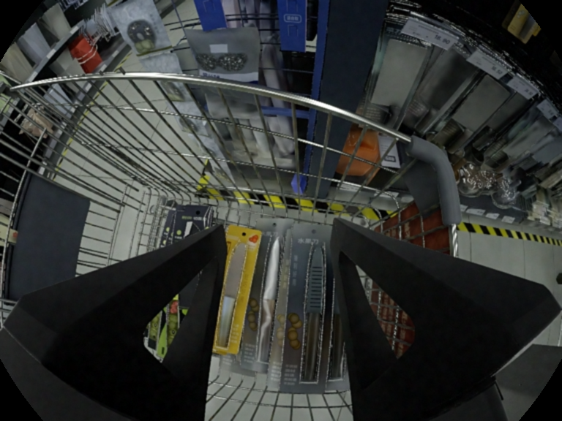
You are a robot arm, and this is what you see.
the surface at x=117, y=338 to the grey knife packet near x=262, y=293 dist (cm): 35.8
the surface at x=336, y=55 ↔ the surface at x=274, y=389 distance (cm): 106.9
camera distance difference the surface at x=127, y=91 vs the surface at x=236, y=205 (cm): 35.2
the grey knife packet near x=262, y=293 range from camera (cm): 36.0
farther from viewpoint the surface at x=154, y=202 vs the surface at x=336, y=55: surface at x=154, y=202
